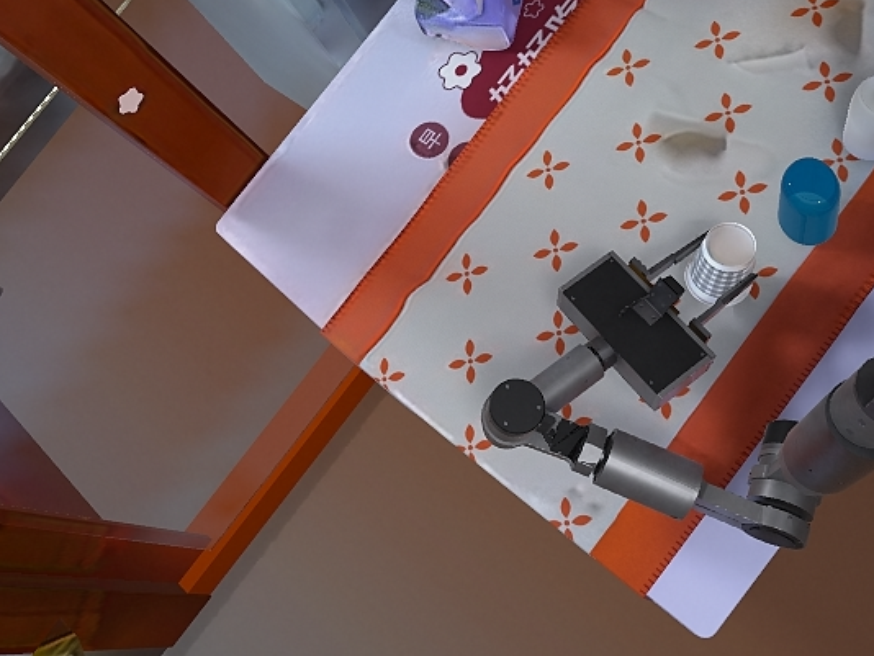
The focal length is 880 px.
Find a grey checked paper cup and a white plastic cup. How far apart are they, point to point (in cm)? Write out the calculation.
Grey checked paper cup: pixel (707, 278), depth ≈ 96.5 cm
White plastic cup: pixel (868, 134), depth ≈ 99.8 cm
Offset in the image plane ≈ 25.4 cm
Depth offset = 99.8 − 96.5 = 3.3 cm
Total distance = √(offset in the image plane² + depth offset²) = √(25.4² + 3.3²) = 25.6 cm
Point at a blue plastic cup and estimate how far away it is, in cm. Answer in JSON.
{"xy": [815, 215], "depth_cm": 96.3}
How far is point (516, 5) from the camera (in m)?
1.255
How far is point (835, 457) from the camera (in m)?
0.677
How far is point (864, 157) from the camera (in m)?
1.044
